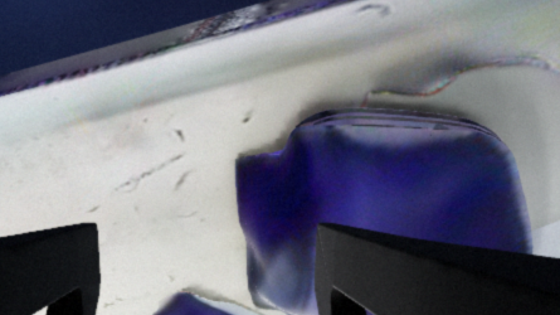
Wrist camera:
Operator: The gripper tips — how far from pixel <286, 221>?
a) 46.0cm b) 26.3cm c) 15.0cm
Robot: b)
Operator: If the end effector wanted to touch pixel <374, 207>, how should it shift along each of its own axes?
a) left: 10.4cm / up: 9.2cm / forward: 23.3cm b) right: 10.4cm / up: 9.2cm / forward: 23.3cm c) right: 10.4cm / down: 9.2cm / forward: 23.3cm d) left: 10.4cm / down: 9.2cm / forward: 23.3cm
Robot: c)
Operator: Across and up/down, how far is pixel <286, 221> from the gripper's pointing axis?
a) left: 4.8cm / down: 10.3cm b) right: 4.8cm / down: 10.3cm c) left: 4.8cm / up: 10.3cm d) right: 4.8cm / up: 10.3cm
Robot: b)
